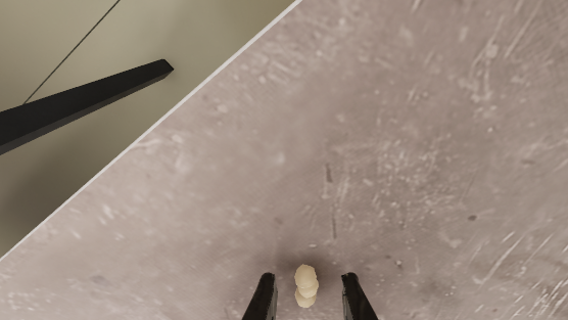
### Relative to where the hand is now, is the point at x=190, y=150 left or right?
[a] right [b] left
[b]

### Would you say the point at x=556, y=42 is less than 2in from the gripper's fingertips?
[a] Yes [b] No
[b]

### I need to center on the point at x=514, y=23. Shift left or right?
[a] right [b] left
[a]

### Looking down the gripper's axis, how far ahead of the tips is the point at x=190, y=150?
0.3in.

